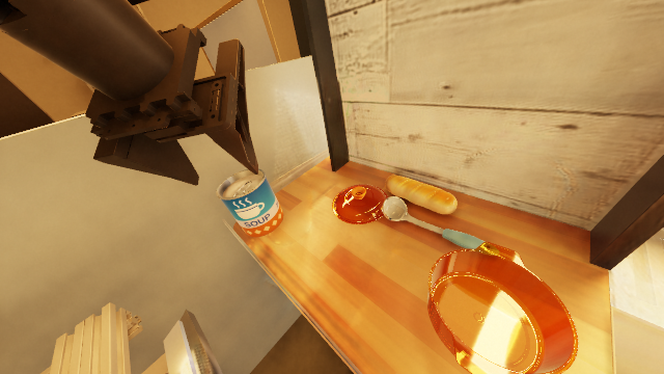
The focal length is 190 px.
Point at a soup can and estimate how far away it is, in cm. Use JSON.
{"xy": [248, 194], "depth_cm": 24.6}
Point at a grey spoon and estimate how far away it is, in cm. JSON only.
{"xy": [393, 210], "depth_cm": 27.2}
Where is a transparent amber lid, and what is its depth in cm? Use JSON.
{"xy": [347, 207], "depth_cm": 28.1}
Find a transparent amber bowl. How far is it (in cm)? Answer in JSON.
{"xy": [471, 290], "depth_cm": 18.1}
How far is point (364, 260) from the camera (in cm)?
22.8
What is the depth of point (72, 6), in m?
0.095
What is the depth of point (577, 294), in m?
0.166
